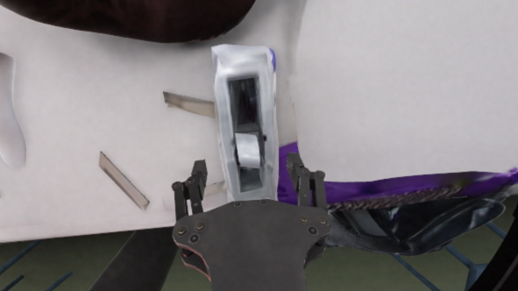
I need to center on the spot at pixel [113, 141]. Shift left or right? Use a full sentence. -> The spot at pixel [113, 141] lies to the gripper's left.
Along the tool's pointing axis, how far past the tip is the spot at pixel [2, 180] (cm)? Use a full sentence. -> The gripper's remaining advance to be level with the spot at pixel [2, 180] is 10.8 cm.
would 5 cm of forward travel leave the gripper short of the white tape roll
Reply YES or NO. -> NO
